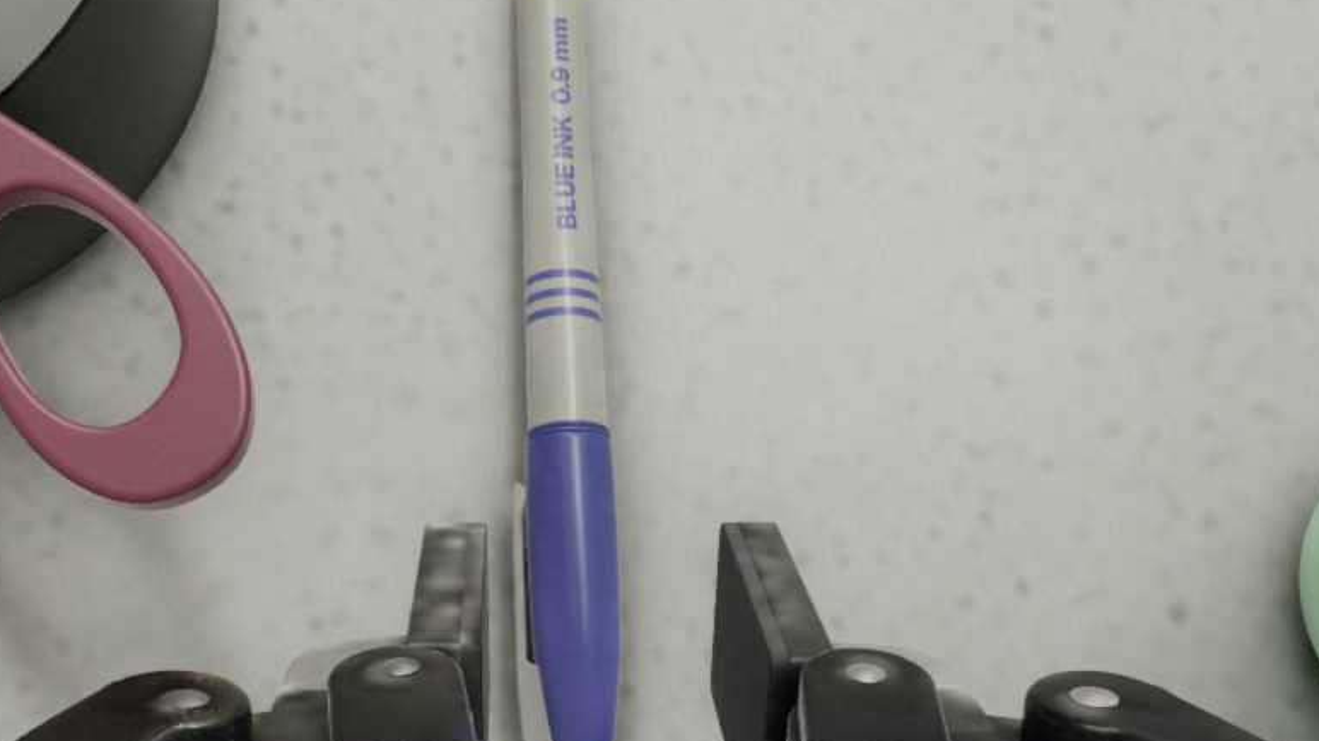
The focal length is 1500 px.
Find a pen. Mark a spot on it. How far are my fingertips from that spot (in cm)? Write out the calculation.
Where the fingertips would meet: pixel (599, 608), depth ~ 18.0 cm
Pen: pixel (559, 321), depth ~ 22.2 cm
Forward = object depth - fingertip depth = 22.2 - 18.0 = 4.2 cm
Right of the fingertips ~ -0.3 cm
Down from the fingertips ~ -3.8 cm
Total distance = sqrt(forward**2 + right**2 + down**2) = sqrt(4.2**2 + (-0.3)**2 + (-3.8)**2) = 5.7 cm
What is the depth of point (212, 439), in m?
0.176
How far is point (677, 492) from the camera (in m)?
0.229
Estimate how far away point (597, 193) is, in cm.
24.0
